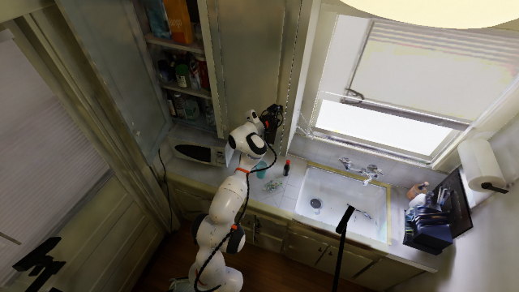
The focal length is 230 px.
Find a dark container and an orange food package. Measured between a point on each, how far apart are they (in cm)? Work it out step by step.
Dark container: at (167, 75), depth ≈ 145.4 cm
Orange food package: at (175, 12), depth ≈ 111.9 cm
Difference in the image plane ≈ 26.7 cm
Depth difference = 145.4 - 111.9 = 33.5 cm
Straight-line distance = sqrt(difference in the image plane^2 + depth difference^2) = sqrt(26.7^2 + 33.5^2) = 42.8 cm
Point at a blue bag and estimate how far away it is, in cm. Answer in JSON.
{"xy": [158, 20], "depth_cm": 118.8}
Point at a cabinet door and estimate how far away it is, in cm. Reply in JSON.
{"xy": [126, 48], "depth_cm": 112.4}
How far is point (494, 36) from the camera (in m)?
0.992
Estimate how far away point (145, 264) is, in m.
2.133
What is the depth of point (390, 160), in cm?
165.0
